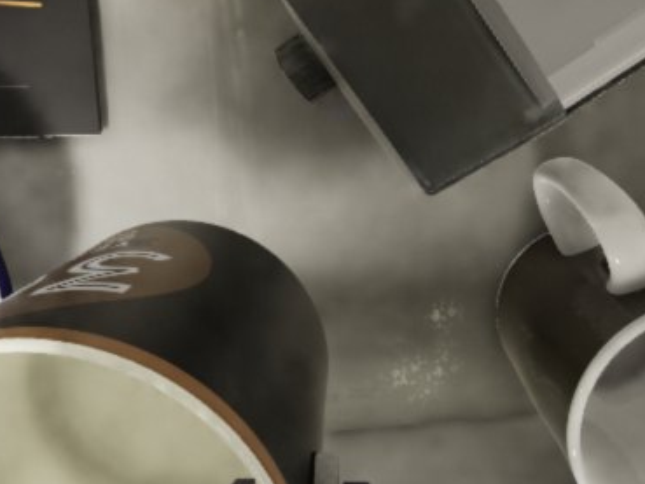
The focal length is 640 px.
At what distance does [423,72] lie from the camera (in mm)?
200

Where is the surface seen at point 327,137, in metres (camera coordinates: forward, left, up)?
(0.286, -0.003, 0.048)

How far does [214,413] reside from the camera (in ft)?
0.353

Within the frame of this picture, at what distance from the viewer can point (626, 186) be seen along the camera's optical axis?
293 millimetres

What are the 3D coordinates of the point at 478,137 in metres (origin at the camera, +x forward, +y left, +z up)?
(0.202, -0.050, 0.034)

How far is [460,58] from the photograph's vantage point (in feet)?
0.650

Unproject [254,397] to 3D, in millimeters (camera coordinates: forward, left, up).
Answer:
(121, 12, -27)

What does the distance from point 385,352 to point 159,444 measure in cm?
14.2

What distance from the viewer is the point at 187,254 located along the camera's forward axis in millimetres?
159

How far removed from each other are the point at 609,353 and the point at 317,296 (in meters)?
0.139

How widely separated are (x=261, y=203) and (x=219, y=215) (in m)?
0.020

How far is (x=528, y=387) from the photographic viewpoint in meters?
0.262

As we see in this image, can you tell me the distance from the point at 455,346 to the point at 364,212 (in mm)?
80

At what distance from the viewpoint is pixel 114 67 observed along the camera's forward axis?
277mm

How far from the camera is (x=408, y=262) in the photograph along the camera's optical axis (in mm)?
304

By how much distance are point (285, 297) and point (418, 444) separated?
0.171 m

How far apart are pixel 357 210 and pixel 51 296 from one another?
18.5cm

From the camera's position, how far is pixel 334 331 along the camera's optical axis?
0.314 metres
